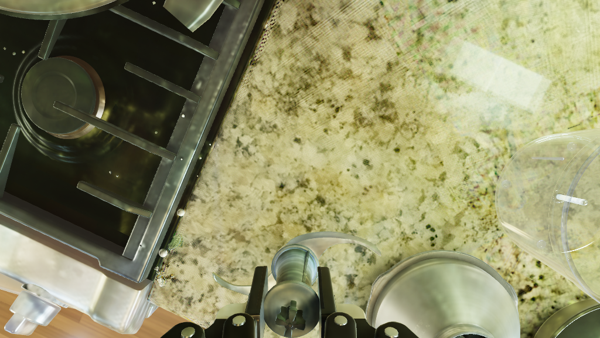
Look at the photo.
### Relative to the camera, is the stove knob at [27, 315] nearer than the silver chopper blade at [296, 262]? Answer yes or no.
no

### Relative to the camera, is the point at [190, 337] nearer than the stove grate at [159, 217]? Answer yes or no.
yes

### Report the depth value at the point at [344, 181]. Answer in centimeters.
32.4

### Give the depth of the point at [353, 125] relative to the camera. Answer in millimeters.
319

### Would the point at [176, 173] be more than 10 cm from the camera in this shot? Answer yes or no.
yes

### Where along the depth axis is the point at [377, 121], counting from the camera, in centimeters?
31.8

